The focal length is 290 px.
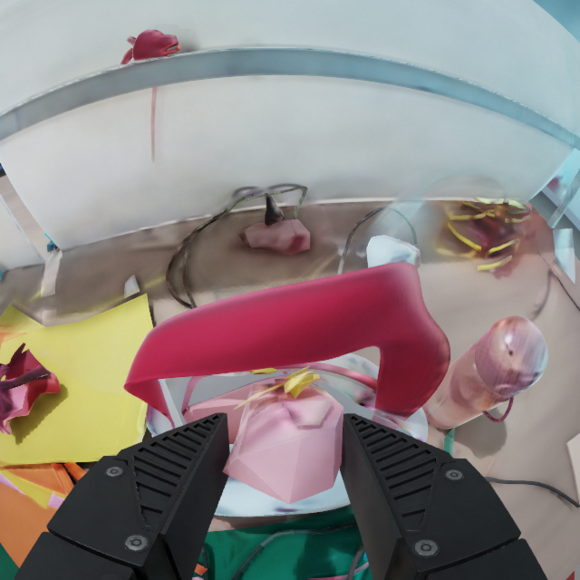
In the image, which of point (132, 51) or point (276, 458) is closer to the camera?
point (276, 458)

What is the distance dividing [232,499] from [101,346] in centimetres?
26.5

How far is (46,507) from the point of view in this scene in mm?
182

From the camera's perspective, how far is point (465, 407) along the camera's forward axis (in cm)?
23.1

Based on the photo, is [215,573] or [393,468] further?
[215,573]

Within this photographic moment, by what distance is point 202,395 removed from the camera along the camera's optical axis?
28.6 cm

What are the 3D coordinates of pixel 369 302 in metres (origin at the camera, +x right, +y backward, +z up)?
(0.042, -0.148, -0.006)

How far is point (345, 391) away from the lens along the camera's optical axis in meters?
0.222

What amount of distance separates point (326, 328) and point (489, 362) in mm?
163

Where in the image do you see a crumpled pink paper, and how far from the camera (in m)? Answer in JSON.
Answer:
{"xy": [18, 396], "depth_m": 0.215}

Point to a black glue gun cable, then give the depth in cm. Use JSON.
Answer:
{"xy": [296, 532], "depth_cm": 21.3}

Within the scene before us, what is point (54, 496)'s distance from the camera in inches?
7.67

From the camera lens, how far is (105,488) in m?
0.048

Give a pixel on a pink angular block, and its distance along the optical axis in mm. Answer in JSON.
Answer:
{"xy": [265, 236], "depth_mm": 451}

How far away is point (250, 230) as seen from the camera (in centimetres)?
45.6

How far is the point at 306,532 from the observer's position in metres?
0.213

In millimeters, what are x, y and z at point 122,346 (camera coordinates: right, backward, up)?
(-212, -320, -72)

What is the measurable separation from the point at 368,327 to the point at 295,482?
9.1cm

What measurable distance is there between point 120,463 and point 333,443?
6.4cm

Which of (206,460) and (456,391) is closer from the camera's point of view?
(206,460)

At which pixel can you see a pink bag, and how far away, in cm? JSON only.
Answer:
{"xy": [293, 452], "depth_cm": 7.6}
